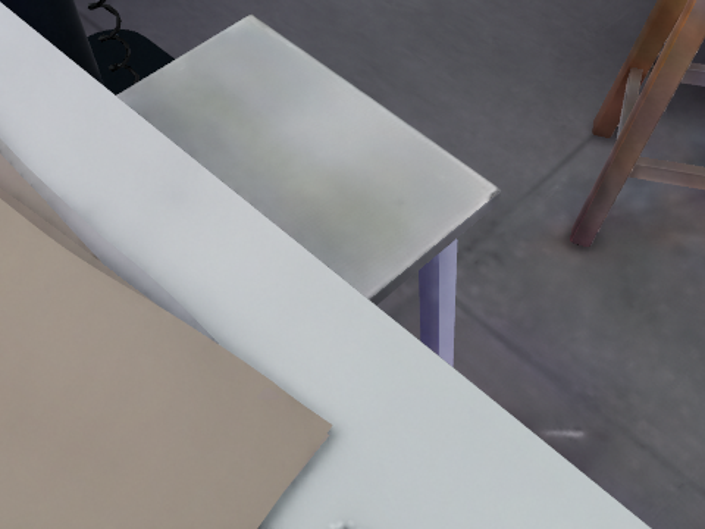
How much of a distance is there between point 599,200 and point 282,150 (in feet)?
2.591

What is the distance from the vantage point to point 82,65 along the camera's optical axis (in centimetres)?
107.2

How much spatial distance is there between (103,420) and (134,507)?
0.056 m

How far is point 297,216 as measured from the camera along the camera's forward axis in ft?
2.417

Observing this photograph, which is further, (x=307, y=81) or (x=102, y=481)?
(x=307, y=81)

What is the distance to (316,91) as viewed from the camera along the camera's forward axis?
0.824m

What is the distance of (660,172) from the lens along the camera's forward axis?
4.404 ft

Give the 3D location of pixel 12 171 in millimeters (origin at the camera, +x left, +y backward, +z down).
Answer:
(236, -586, -65)

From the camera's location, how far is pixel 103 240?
21.91 inches

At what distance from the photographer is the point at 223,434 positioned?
46.8 cm

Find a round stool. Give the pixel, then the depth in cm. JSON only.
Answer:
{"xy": [617, 106], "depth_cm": 156.4}

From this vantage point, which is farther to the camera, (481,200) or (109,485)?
(481,200)

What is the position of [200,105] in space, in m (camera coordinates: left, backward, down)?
(0.148, -0.817, -0.155)

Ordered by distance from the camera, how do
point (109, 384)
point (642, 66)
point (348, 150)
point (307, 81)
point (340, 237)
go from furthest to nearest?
point (642, 66), point (307, 81), point (348, 150), point (340, 237), point (109, 384)

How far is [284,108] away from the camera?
2.664 ft

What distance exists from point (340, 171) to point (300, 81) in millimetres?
124

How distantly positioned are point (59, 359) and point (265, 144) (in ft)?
1.134

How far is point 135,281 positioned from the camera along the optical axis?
53.7 centimetres
